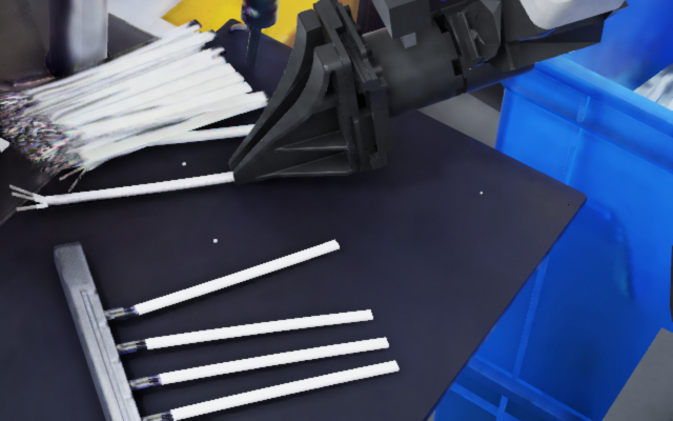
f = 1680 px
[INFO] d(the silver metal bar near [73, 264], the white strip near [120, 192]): 8 cm
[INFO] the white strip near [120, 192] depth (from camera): 108 cm
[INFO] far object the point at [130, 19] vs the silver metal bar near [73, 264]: The point at [130, 19]
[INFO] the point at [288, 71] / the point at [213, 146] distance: 9 cm
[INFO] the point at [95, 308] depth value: 100 cm
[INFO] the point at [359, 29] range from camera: 106 cm
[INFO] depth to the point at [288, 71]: 108 cm
